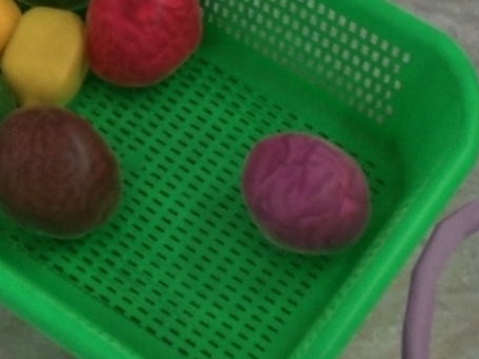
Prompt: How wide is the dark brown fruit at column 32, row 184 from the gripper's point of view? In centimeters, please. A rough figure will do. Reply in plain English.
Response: Around 8 cm, I'd say.

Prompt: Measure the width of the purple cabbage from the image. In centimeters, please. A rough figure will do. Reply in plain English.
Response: 7 cm, roughly.

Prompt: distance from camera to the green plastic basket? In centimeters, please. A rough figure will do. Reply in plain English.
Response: 59 cm.

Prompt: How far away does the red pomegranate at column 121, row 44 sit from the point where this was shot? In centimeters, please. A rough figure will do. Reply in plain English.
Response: Around 67 cm.

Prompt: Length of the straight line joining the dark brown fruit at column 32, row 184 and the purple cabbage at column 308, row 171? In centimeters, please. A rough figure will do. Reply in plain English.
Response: My estimate is 16 cm.

